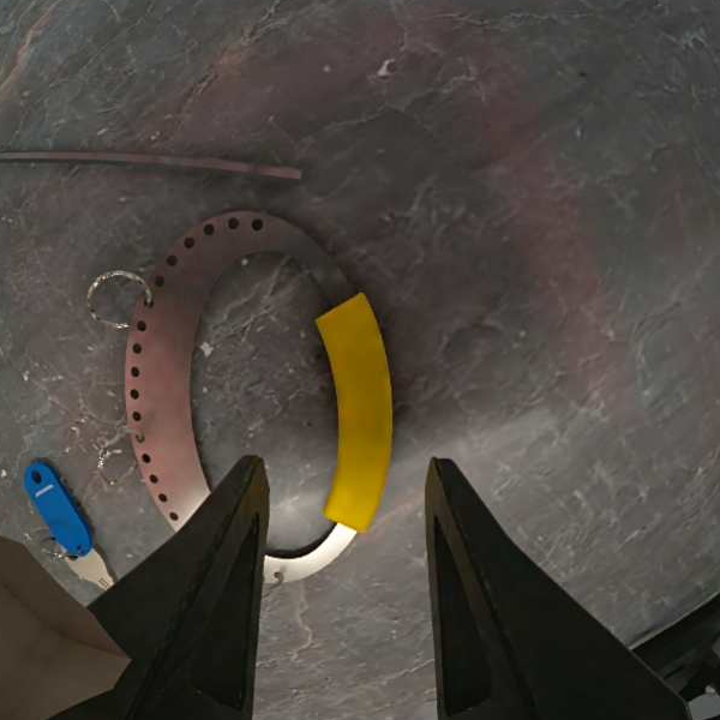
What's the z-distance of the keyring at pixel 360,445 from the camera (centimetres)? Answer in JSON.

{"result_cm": 13.6}

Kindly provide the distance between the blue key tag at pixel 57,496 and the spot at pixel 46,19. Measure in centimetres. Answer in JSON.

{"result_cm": 21.5}

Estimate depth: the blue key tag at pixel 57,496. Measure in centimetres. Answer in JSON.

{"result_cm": 14.4}

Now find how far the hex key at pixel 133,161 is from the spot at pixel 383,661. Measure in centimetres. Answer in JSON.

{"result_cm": 23.1}

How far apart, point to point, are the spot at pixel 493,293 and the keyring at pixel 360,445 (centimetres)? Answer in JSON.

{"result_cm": 6.6}

